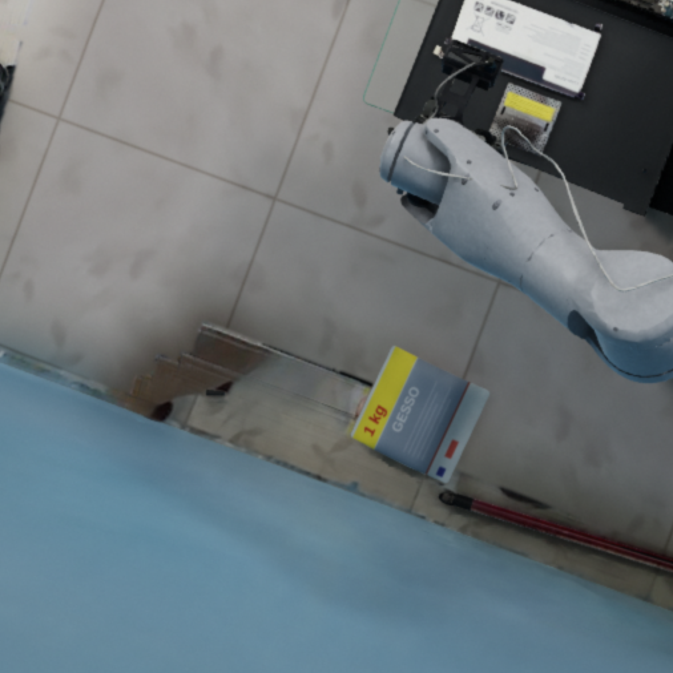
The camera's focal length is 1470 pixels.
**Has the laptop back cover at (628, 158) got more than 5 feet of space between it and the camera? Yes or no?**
yes

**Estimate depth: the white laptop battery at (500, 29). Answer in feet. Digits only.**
6.5

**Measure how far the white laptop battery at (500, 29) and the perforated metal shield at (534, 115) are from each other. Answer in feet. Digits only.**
0.4

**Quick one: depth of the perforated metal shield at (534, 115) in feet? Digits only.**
6.5

